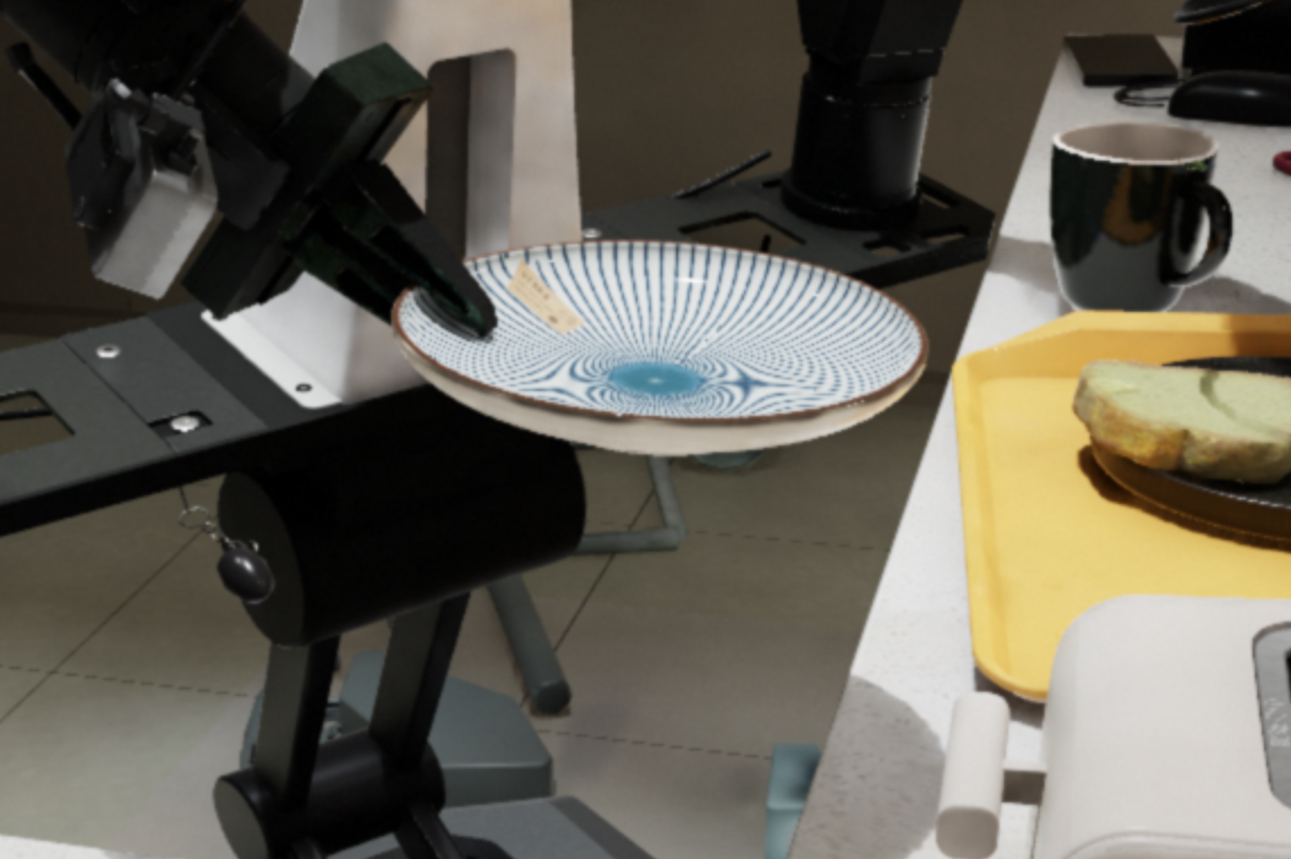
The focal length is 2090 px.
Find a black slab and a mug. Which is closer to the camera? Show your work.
Black slab: at (1142, 62), depth ~ 176.6 cm
Mug: at (1106, 179), depth ~ 114.1 cm
Comparison: 114.1 < 176.6
Closer: mug
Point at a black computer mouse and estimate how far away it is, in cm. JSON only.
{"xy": [1210, 89], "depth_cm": 160.5}
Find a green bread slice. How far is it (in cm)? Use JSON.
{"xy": [1264, 432], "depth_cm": 94.8}
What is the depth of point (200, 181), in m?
0.66
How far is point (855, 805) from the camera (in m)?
0.73
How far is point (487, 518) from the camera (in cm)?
120.1
